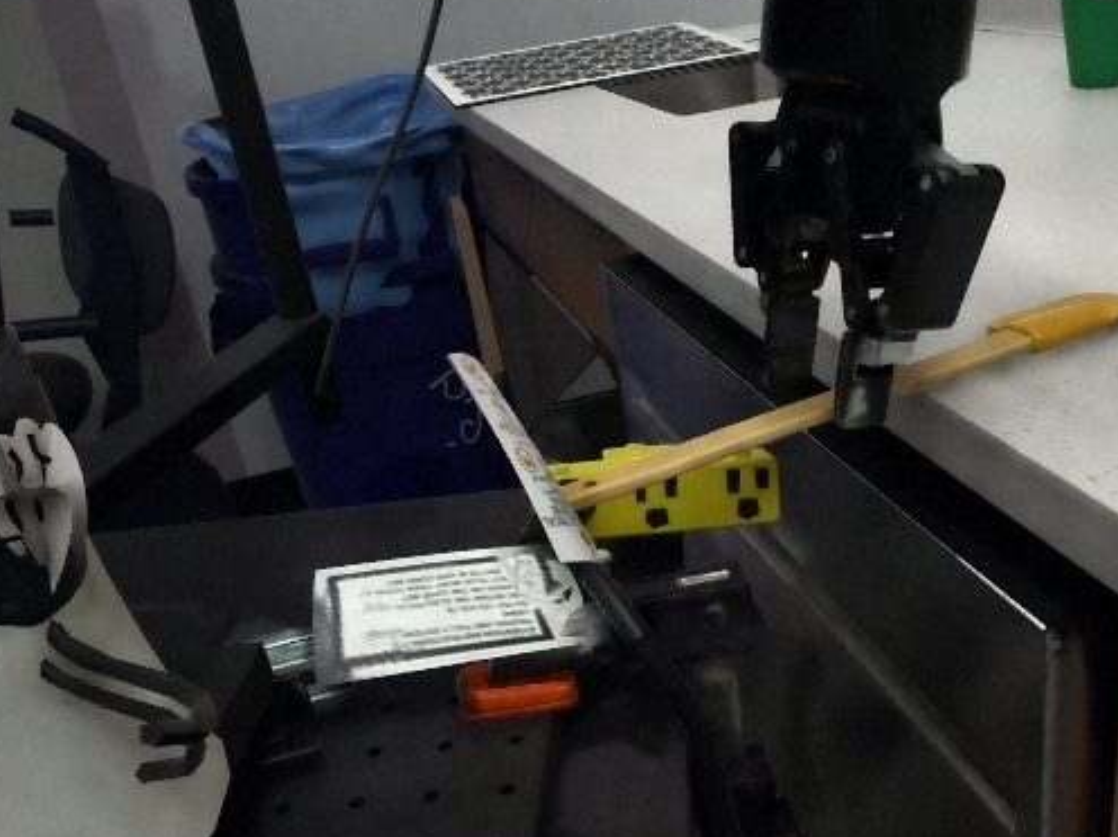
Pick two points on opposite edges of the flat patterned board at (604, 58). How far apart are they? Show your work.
True size ~ 39.9 cm
Edges: (436, 88), (728, 37)
Size in the image = sqrt((728 - 436)**2 + (88 - 37)**2) = 296 px
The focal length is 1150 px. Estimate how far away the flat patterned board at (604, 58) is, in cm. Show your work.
Distance = focal length * true size / size in the image = 1150 * 39.9 / 296 = 155.0 cm
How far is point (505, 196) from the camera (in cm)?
147.9
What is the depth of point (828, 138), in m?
0.423
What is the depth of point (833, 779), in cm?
71.3
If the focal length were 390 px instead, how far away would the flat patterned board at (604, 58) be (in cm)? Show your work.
Distance = focal length * true size / size in the image = 390 * 39.9 / 296 = 52.6 cm
